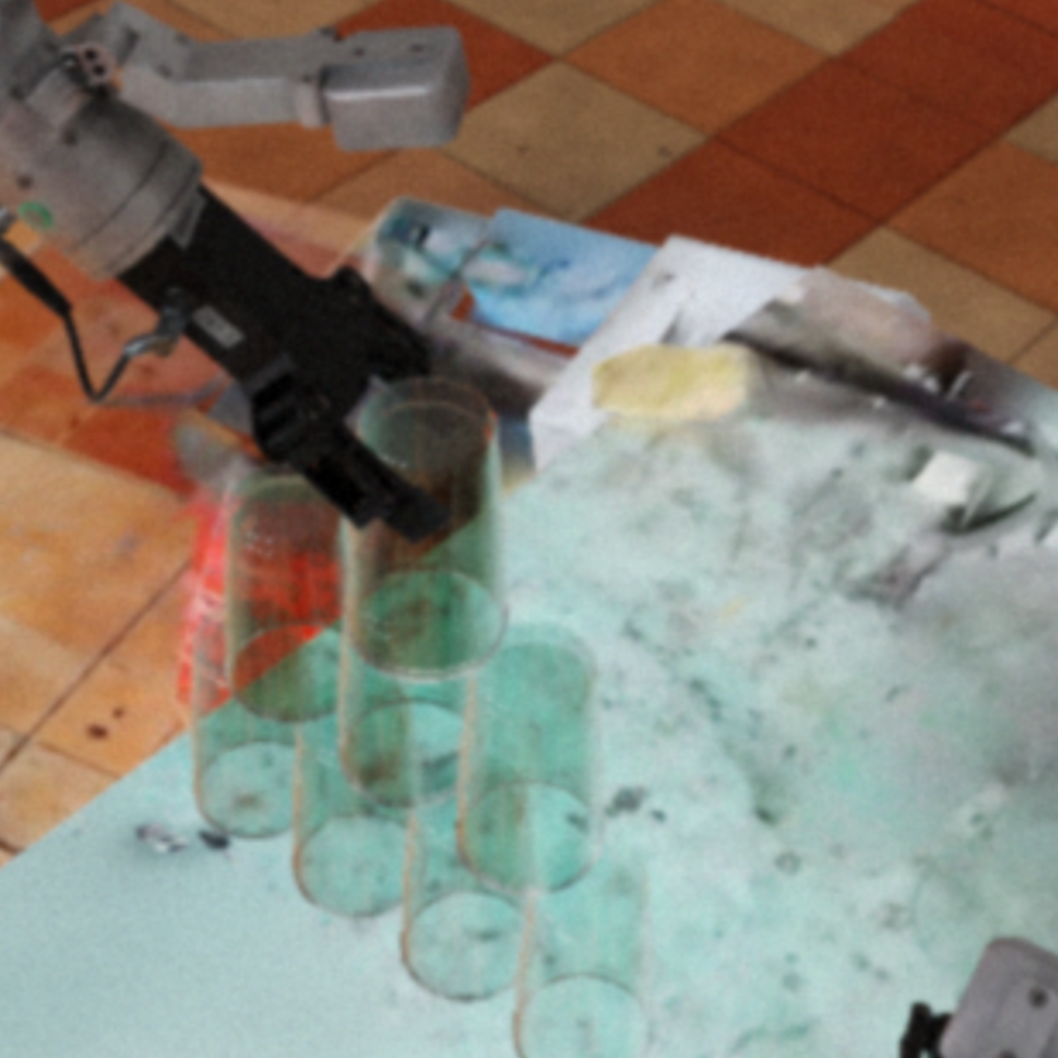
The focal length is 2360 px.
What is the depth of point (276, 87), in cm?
78.4
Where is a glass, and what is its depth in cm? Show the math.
Location: (434, 431)
Endpoints: (427, 378), (427, 682)
Apparent size = 682 - 378 = 304 px
Real size ≈ 12.4 cm
Depth = focal length · real size / apparent size = 2360 · 12.4 / 304 = 96.3 cm
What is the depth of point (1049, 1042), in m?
0.681
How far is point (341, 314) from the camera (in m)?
0.883
